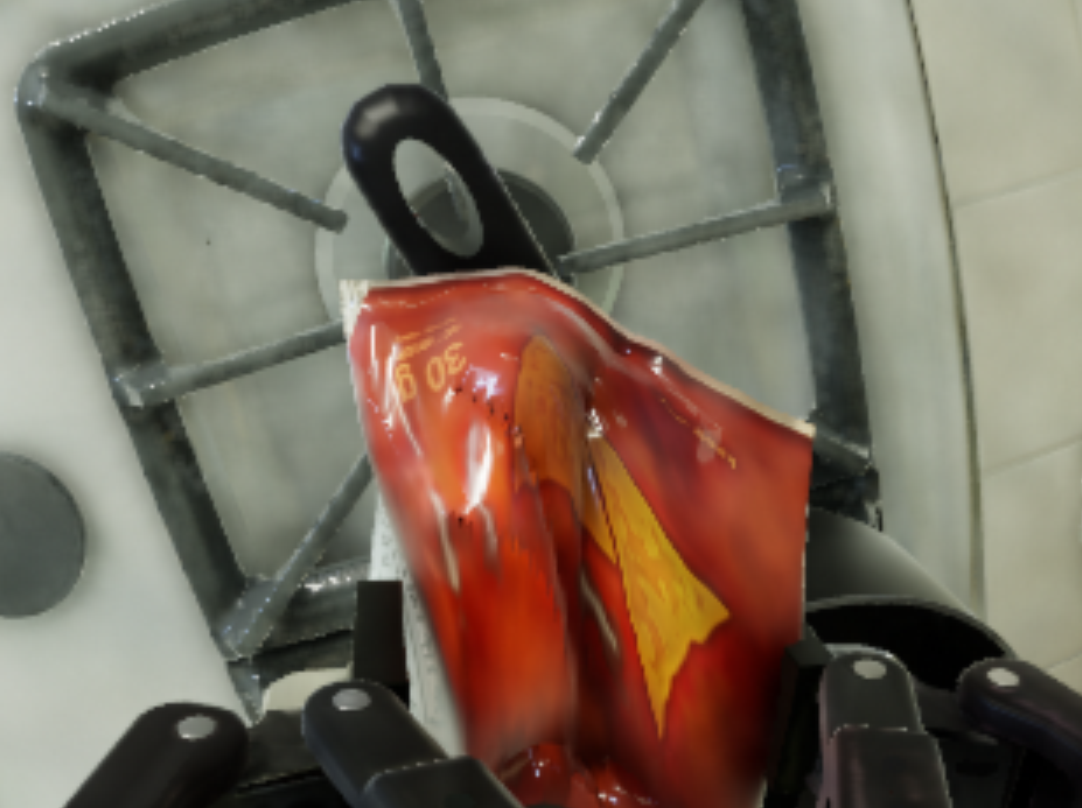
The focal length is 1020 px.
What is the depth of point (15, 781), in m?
0.40
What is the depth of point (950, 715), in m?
0.12
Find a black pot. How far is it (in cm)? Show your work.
Location: (498, 250)
Endpoints: (385, 234), (493, 166)
Size in the image = sqrt((493 - 385)^2 + (234 - 166)^2) = 128 px
Actual size ≈ 2.5 cm
Depth = focal length * actual size / size in the image = 1020 * 2.5 / 128 = 19.9 cm
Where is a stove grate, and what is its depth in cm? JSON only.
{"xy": [250, 617], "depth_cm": 35.7}
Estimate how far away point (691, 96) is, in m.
0.35
